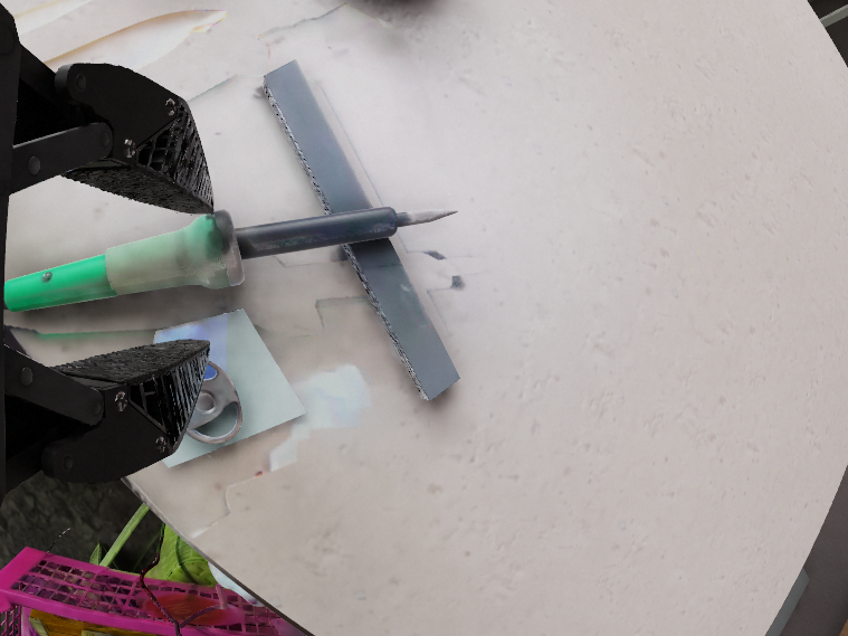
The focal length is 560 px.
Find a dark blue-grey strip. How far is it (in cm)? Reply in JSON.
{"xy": [397, 315], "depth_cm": 25.1}
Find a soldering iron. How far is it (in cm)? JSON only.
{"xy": [215, 258], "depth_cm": 21.2}
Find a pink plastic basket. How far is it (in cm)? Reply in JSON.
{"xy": [83, 576], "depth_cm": 43.2}
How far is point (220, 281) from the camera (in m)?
0.218
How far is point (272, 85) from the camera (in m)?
0.252
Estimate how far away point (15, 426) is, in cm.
9.4
